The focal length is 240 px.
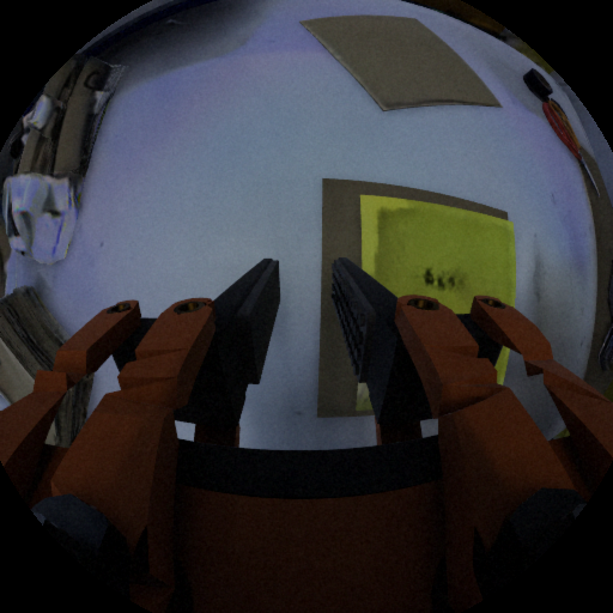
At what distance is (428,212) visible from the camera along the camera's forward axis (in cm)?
16.4

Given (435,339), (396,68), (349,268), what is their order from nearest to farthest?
(435,339)
(349,268)
(396,68)

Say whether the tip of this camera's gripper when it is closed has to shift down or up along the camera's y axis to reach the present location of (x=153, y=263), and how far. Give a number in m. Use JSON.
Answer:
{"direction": "up", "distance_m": 0.024}

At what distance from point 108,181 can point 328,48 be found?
276 millimetres

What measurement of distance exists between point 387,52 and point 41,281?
1.699 feet

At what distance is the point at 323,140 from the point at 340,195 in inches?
2.12

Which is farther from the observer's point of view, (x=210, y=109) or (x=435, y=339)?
(x=210, y=109)

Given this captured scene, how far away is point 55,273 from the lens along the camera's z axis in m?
0.170

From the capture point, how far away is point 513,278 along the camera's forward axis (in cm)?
17.0

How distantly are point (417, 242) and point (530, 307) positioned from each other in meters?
0.168

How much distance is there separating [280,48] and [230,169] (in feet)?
0.577

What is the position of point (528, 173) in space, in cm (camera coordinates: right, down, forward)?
(26.7, -16.1, 16.0)

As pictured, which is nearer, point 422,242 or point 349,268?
point 349,268

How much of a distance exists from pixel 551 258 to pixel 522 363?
0.134m

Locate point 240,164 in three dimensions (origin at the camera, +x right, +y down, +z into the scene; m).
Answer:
(-0.054, -0.116, 0.163)

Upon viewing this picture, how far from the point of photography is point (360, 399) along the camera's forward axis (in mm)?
180

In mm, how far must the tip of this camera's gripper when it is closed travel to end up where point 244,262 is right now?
80

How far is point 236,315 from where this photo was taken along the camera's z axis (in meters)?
0.050

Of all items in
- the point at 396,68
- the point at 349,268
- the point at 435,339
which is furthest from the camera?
the point at 396,68

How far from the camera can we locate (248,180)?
0.542ft

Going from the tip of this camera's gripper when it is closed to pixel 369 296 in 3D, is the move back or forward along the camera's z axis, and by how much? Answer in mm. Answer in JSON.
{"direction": "back", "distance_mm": 52}

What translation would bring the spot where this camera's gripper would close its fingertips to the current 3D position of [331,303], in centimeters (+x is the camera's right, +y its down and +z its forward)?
(1.9, 1.0, 6.3)

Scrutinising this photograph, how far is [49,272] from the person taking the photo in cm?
17.0

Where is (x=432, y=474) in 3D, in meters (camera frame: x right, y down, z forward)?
(0.011, 0.015, 0.015)

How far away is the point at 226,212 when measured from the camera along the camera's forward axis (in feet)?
0.551

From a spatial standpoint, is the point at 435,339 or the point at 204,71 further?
the point at 204,71

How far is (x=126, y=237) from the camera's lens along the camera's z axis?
16.8 cm
